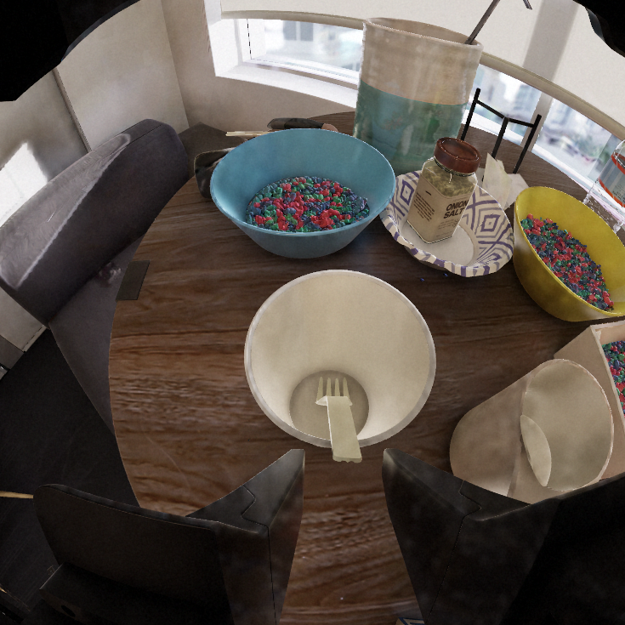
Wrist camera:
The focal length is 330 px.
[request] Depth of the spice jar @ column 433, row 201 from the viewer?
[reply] I'd say 0.285 m.
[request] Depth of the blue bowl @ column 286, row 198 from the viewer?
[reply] I'd say 0.330 m.
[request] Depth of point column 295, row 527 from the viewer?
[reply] I'd say 0.073 m.
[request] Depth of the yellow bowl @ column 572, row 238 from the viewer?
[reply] I'd say 0.312 m.
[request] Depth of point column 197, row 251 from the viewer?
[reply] I'd say 0.326 m.
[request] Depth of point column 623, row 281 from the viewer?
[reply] I'd say 0.251 m.
